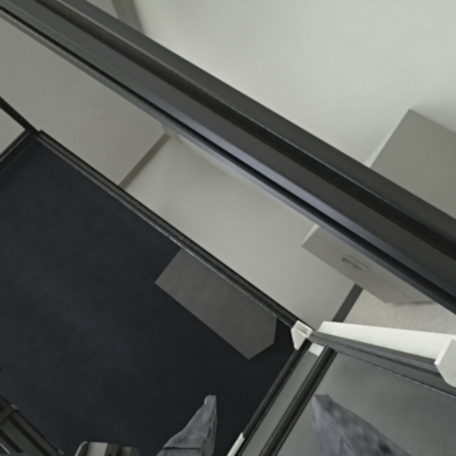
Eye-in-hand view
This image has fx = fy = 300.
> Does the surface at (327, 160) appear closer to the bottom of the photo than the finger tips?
No
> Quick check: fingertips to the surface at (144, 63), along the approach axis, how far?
Approximately 2.4 in
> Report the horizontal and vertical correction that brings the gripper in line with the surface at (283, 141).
Right by 0.3 in, up by 3.3 in
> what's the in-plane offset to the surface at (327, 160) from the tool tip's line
Right by 0.9 in, up by 3.1 in
